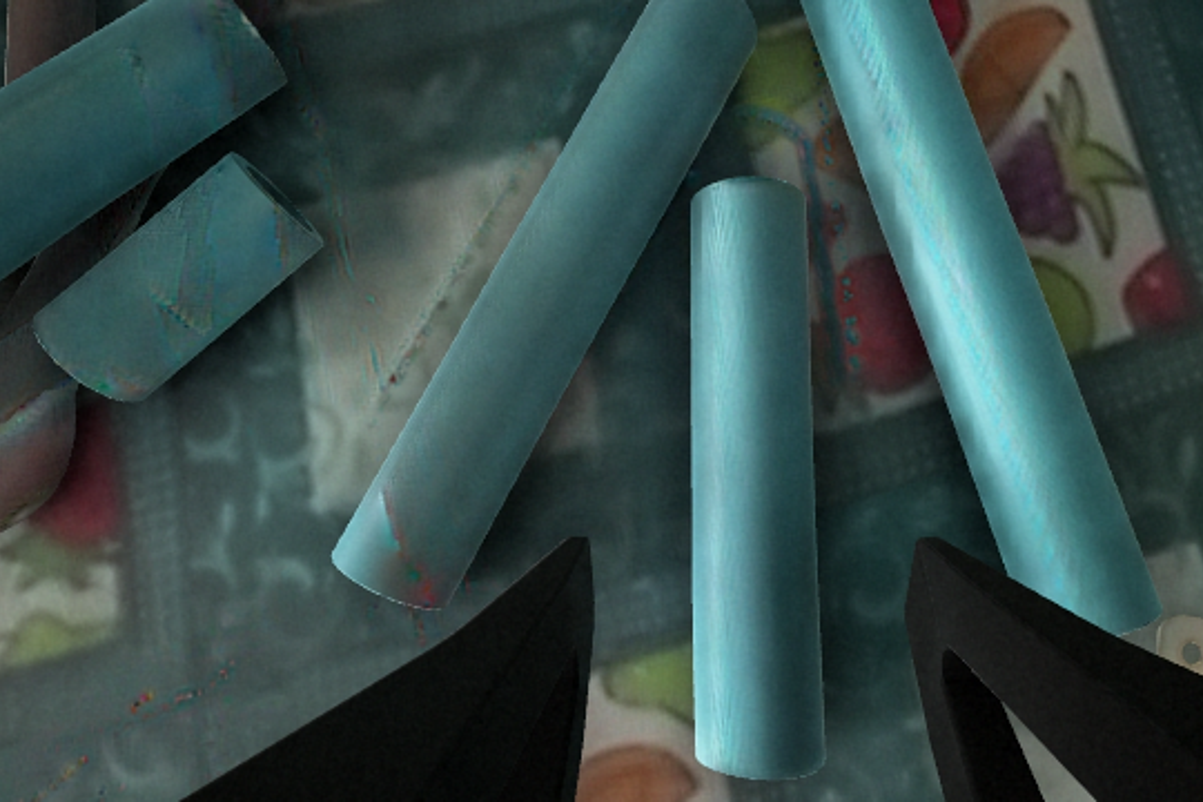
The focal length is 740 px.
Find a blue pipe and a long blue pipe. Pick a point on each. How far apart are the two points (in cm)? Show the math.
Blue pipe: at (763, 502), depth ≈ 11.8 cm
Long blue pipe: at (1041, 471), depth ≈ 11.9 cm
Offset in the image plane ≈ 4.5 cm
Depth offset = 11.9 − 11.8 = 0.1 cm
Total distance = √(offset in the image plane² + depth offset²) = √(4.5² + 0.1²) = 4.5 cm
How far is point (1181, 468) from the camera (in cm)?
13.9
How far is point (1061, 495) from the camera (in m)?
0.118
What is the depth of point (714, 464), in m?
0.121
